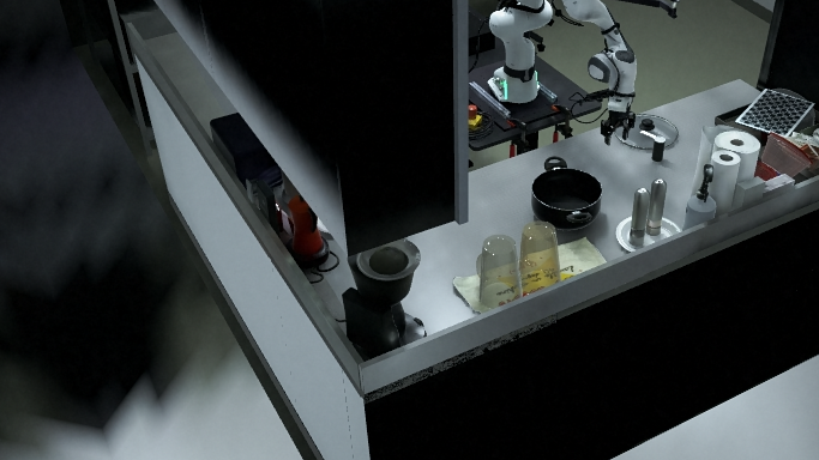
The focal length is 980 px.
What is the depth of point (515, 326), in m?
2.960
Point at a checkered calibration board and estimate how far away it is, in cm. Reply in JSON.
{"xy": [764, 119], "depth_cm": 367.5}
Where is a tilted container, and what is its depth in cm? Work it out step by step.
Pixel: (792, 162)
Edge pixels: (765, 146), (802, 170)
Size in the image = √((802 − 765)² + (170 − 146)²) = 44 px
Actual size ≈ 14.9 cm
Distance from the camera = focal length × actual size ÷ size in the image = 980 × 14.9 ÷ 44 = 331.9 cm
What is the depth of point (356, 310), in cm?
279.8
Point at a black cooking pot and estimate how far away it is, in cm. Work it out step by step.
Pixel: (579, 193)
Edge pixels: (534, 179), (597, 215)
Size in the image = √((597 − 534)² + (215 − 179)²) = 73 px
Actual size ≈ 25.5 cm
Distance from the camera = focal length × actual size ÷ size in the image = 980 × 25.5 ÷ 73 = 342.3 cm
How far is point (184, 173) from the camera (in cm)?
436.0
